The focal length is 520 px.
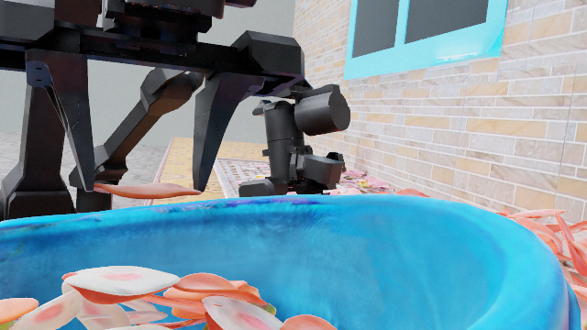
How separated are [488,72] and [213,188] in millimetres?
850

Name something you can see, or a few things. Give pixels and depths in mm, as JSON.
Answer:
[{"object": "orange disc", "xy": [205, 281], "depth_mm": 367}, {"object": "white disc", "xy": [126, 280], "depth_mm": 314}, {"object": "orange chip", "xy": [152, 189], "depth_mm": 293}]

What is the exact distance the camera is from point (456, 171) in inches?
55.31

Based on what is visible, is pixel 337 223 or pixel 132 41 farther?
pixel 337 223

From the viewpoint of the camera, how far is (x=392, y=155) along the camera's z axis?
6.061ft

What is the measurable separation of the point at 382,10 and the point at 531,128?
3.635ft

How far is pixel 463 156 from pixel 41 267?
115.7cm

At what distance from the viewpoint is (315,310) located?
0.415 meters

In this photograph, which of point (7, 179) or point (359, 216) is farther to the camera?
point (7, 179)

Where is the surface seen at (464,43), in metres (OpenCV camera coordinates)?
(0.471, -0.335, 1.420)

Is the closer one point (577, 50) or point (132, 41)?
point (132, 41)

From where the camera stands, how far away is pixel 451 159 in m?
1.435

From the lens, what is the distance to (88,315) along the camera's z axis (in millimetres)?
347

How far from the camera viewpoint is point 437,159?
1.513 meters

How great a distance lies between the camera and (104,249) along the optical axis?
46.2cm

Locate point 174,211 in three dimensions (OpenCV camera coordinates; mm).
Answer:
(-112, 44, 487)

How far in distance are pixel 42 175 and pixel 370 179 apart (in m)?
1.414

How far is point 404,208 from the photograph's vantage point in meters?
0.364
